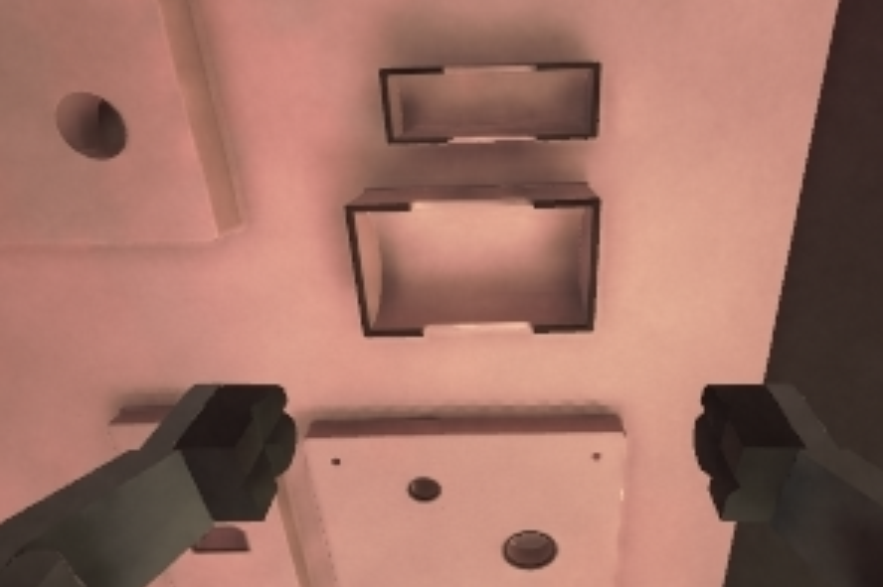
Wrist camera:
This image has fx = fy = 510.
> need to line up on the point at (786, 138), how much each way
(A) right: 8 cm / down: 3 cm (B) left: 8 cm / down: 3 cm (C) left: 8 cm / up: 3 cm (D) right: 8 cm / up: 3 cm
(D)
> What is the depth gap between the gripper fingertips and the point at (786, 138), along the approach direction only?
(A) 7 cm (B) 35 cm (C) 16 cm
(A)
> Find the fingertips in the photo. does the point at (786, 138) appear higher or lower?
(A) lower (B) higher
(B)
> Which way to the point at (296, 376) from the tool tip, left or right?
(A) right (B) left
(B)
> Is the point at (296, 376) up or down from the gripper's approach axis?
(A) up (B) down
(B)
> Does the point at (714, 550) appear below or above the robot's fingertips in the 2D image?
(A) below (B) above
(A)
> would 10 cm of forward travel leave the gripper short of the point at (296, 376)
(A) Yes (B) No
(B)
